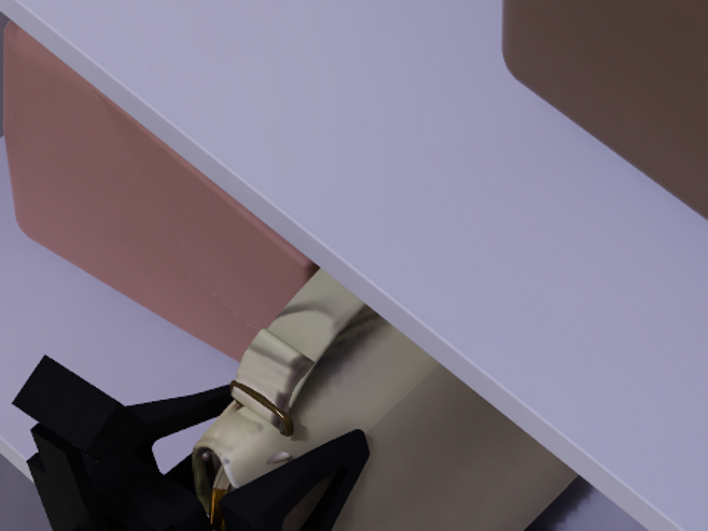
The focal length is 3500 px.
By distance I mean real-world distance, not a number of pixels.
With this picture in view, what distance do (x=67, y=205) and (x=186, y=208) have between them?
0.091 meters

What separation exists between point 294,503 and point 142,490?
58 millimetres

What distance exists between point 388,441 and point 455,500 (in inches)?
2.33

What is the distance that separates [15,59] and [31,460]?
232 mm

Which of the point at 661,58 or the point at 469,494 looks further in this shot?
the point at 469,494

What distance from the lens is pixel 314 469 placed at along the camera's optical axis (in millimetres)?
1340

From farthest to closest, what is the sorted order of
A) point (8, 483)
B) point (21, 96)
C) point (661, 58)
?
1. point (8, 483)
2. point (21, 96)
3. point (661, 58)

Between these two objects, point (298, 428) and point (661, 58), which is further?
point (298, 428)

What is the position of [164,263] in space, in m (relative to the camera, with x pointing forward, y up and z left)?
(1.531, 0.001, 0.083)

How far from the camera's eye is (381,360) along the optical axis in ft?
4.500

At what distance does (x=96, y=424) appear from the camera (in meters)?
1.265

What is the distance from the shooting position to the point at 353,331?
4.492ft

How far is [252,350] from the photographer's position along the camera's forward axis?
1.346m

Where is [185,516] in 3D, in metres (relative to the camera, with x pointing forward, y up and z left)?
(1.320, -0.095, 0.064)

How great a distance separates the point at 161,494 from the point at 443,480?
0.138 m

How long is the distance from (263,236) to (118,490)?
150mm

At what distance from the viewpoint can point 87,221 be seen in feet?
5.094

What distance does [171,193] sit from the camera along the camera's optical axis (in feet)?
4.882

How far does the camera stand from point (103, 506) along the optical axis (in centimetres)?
132.8

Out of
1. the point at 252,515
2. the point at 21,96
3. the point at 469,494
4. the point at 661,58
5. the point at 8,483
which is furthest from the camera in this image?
the point at 8,483

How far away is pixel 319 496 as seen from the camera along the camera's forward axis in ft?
4.465

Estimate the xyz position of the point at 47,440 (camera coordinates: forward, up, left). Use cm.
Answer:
(127.8, -6.4, 11.2)
